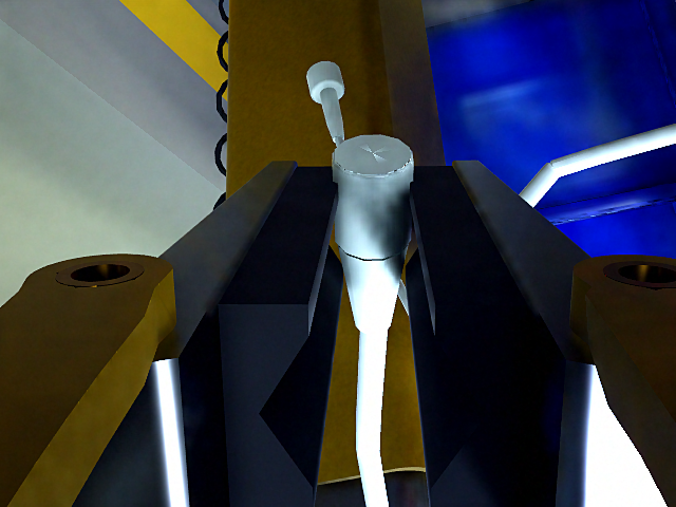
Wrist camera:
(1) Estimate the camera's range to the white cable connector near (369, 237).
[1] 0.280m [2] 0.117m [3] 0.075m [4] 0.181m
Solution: [2]
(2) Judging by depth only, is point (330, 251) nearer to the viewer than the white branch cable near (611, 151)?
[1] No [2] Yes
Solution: [2]
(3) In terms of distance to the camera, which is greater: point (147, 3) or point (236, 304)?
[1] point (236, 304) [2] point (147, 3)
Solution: [2]
